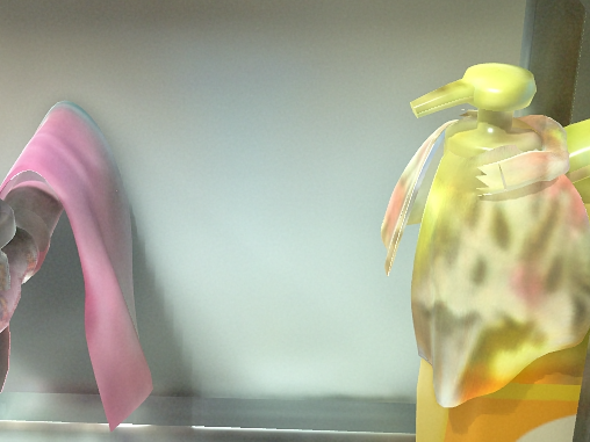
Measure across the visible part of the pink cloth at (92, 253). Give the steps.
Real size ≈ 15.6 cm
Edge pixels: (34, 134), (149, 369)
Size in pixels = √((149 - 34)² + (369 - 134)²) = 262 px
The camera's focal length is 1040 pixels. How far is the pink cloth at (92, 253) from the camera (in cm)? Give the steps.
Depth = focal length · real size / size in pixels = 1040 · 15.6 / 262 = 61.9 cm
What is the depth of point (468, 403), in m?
0.487
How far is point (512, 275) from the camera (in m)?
0.451
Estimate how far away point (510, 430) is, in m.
0.488
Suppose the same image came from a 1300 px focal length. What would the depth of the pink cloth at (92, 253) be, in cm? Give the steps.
Depth = focal length · real size / size in pixels = 1300 · 15.6 / 262 = 77.4 cm
